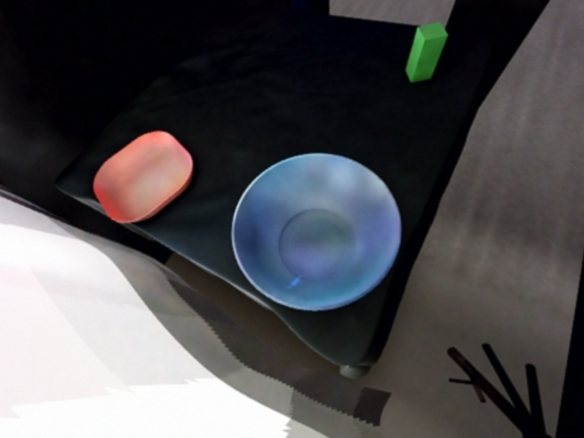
When you look at this photo, can you tell me which of the two, the blue bowl located at (315, 221) or the pink dish located at (167, 162), is positioned farther away from the camera that took it?
The farther one is the pink dish.
Which one is closer to the lens, the spot at pixel (317, 33) or the green block located at (424, 39), in this image?
The green block located at (424, 39), by the look of it.
Find the depth of the spot at pixel (364, 59). Roughly is fine.
That's 40cm.
So how far away from us is the spot at pixel (264, 50) in this picture? Roughly is fine.
Its depth is about 45cm.
